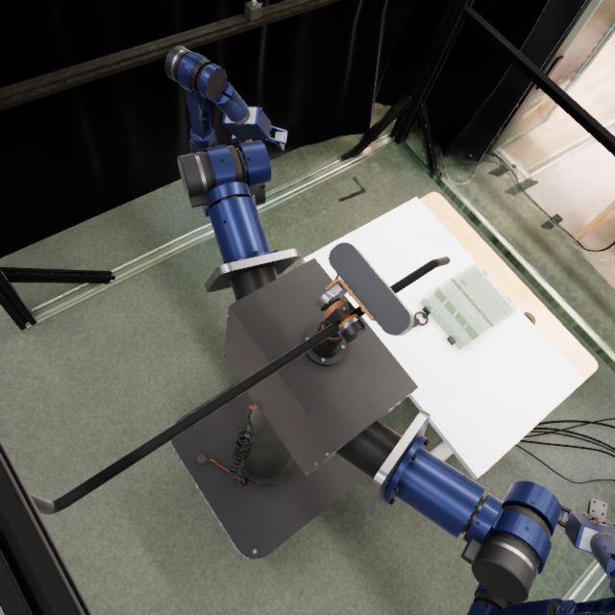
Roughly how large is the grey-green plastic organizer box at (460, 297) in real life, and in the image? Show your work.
Actual size ~ 19.9 cm
Opposite edges: (446, 280), (488, 330)
Apparent size = sqrt((488 - 446)**2 + (330 - 280)**2) = 65 px
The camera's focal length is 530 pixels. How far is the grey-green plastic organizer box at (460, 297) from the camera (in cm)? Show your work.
Depth = focal length * actual size / apparent size = 530 * 19.9 / 65 = 162.3 cm
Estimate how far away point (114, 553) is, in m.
1.81
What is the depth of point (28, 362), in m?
2.04
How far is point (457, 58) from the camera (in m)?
2.40
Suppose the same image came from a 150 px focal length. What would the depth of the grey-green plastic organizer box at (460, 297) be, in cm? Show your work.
Depth = focal length * actual size / apparent size = 150 * 19.9 / 65 = 45.9 cm
